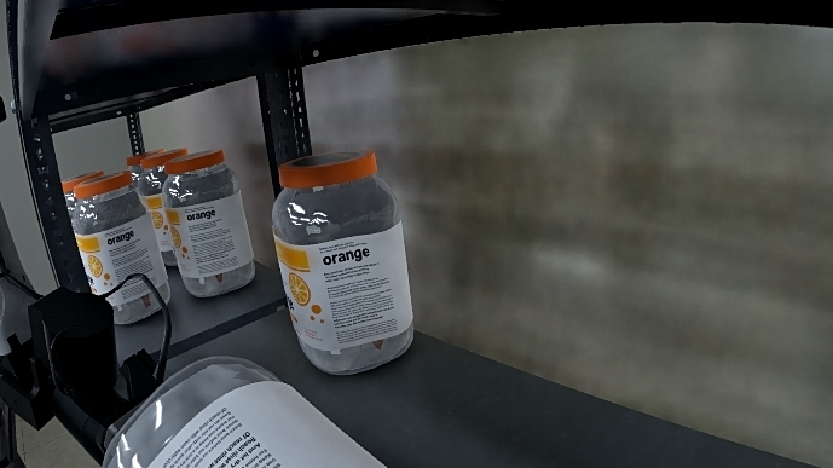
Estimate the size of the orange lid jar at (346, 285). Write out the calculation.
Physical span ~ 24.3 cm
Edge pixels: (325, 153), (361, 371)
Span in the image = sqrt((361 - 325)**2 + (371 - 153)**2) = 221 px
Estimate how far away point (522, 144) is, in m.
0.89
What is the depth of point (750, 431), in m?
0.74
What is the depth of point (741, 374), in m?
0.73
